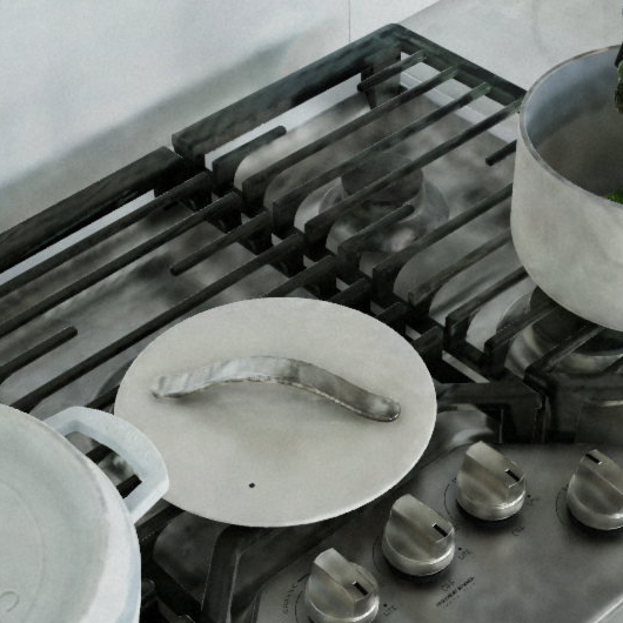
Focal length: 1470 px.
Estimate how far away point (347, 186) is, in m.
1.132
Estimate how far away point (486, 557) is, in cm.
88.3
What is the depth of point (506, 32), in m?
1.311
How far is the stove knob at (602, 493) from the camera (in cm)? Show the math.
Physical span ≈ 4.0 cm
Edges: (583, 522), (621, 467)
Span in the image = √((621 − 583)² + (522 − 467)²) = 67 px
Depth = focal length × physical span ÷ span in the image = 1470 × 4.0 ÷ 67 = 87.8 cm
